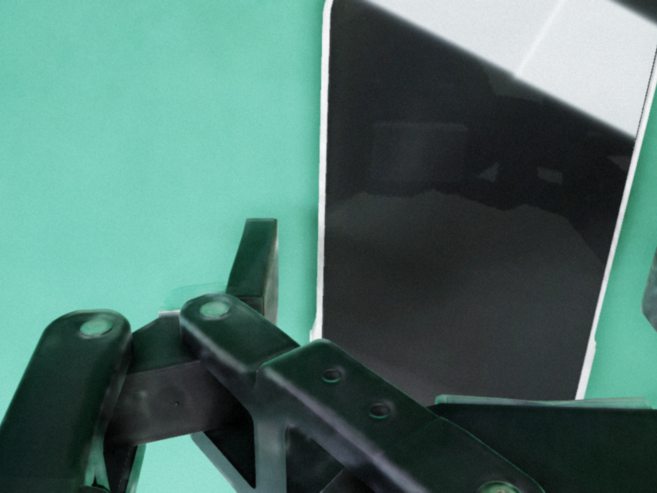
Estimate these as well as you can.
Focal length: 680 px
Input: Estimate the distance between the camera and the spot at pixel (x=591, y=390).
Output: 198 millimetres
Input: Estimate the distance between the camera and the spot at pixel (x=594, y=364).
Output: 194 millimetres
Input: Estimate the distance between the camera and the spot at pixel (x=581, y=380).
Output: 184 millimetres
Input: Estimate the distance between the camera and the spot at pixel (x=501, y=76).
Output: 149 millimetres
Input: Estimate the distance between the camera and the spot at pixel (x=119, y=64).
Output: 157 millimetres
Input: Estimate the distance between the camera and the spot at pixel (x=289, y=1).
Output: 152 millimetres
